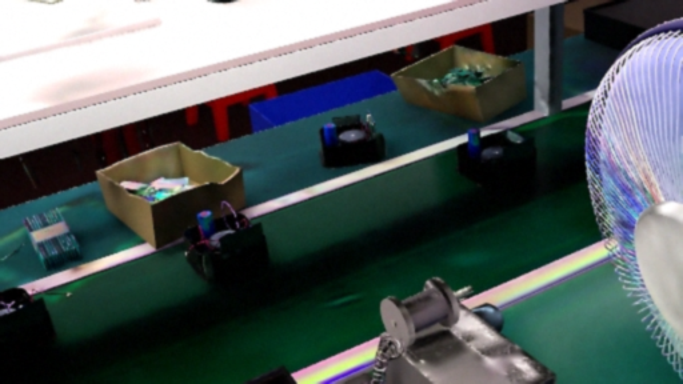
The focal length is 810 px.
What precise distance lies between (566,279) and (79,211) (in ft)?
2.92

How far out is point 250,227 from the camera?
4.120 feet

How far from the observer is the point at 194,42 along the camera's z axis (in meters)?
0.85

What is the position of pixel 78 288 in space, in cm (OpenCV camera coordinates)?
(-41.6, 15.3, 127.9)

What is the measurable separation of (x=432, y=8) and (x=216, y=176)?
2.344 feet

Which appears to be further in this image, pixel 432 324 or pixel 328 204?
pixel 328 204

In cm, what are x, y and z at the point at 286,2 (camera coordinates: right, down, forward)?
(-6.6, -22.6, 96.4)

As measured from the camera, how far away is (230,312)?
1178mm

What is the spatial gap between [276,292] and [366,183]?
0.36 metres

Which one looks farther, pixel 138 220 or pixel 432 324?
pixel 138 220

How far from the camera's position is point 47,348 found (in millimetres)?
1147

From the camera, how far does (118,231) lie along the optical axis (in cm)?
142.9

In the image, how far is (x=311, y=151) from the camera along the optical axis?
1643 millimetres

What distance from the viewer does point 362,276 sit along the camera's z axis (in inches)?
48.23

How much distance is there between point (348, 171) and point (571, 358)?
64.2cm

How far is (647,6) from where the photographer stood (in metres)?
2.06

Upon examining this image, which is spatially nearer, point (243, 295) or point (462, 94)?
point (243, 295)
